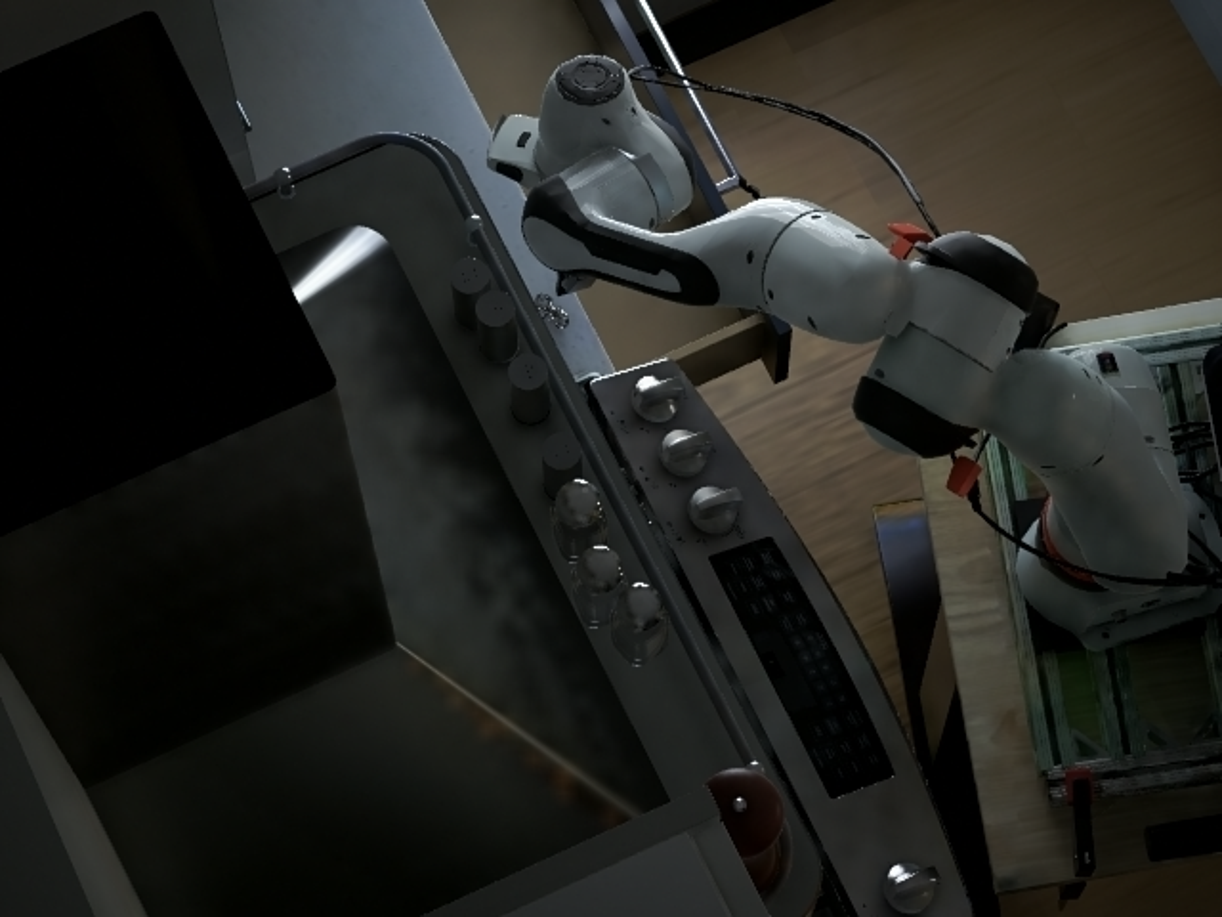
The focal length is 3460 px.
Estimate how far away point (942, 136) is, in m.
4.80
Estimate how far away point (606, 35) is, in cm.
398.1
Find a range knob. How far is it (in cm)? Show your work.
Pixel: (646, 400)
Edges: (632, 399), (679, 399)
Size in the image = 679 - 632 = 47 px
Actual size: about 5.3 cm
Distance from the camera = focal length * actual size / size in the image = 3460 * 5.3 / 47 = 390.2 cm
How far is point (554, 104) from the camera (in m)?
3.38
